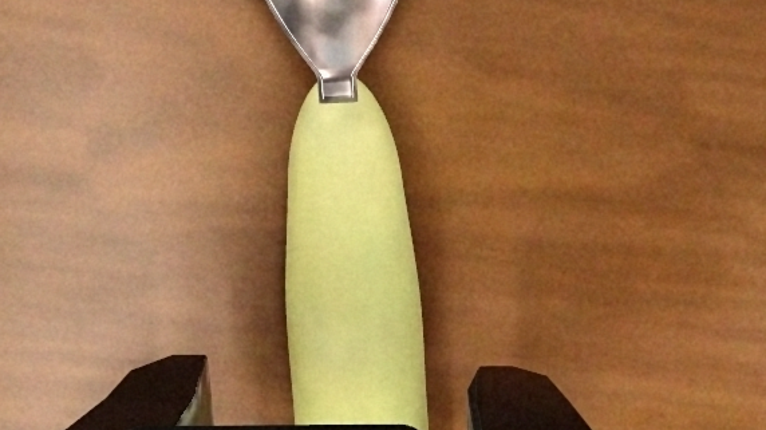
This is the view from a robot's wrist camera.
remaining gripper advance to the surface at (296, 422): 0.6 cm.
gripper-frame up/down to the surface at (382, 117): Up 4.8 cm.
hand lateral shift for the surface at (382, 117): Right 0.7 cm.
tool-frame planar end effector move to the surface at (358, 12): Right 0.4 cm, then up 6.3 cm.
